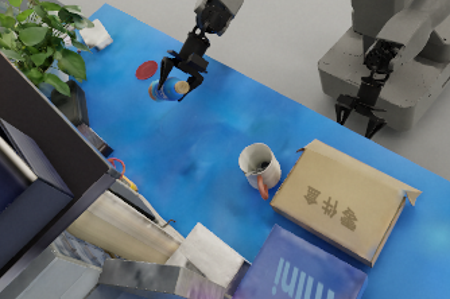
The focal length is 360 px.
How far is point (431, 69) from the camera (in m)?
1.53
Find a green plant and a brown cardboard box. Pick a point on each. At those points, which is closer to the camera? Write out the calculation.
Green plant: at (41, 61), depth ≈ 109.6 cm
Brown cardboard box: at (369, 198), depth ≈ 71.7 cm
Comparison: 71.7 < 109.6
Closer to the camera: brown cardboard box
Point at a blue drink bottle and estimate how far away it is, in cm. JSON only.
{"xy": [167, 89], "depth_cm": 86.7}
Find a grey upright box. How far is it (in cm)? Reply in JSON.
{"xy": [135, 282], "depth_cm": 54.6}
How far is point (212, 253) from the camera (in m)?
0.73
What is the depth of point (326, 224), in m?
0.73
